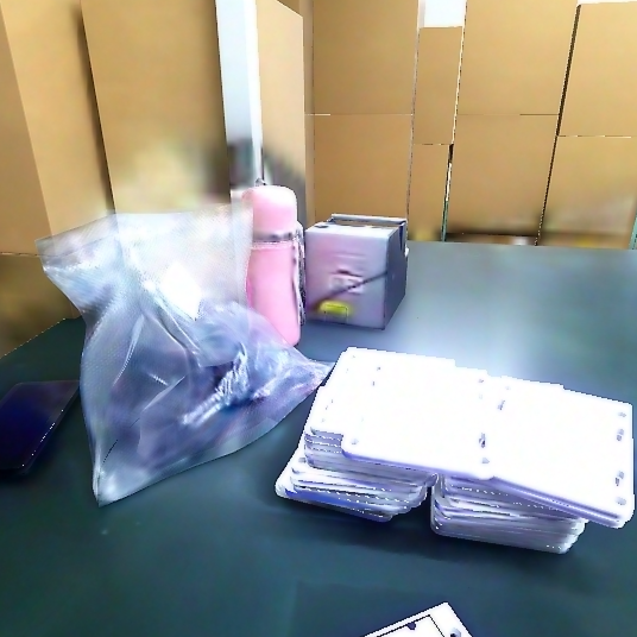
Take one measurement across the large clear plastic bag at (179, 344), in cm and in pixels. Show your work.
True span: about 24.4 cm
Edges: (124, 210), (225, 454)
Span in pixels = sqrt((225 - 124)^2 + (454 - 210)^2) = 264 px
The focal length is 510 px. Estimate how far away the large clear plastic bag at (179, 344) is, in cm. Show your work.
Distance from the camera = focal length * true span / span in pixels = 510 * 24.4 / 264 = 47.1 cm
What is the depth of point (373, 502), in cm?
40.2
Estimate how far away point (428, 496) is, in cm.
44.3
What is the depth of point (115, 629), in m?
0.332
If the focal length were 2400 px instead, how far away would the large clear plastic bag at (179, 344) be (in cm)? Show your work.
Distance from the camera = focal length * true span / span in pixels = 2400 * 24.4 / 264 = 221.8 cm
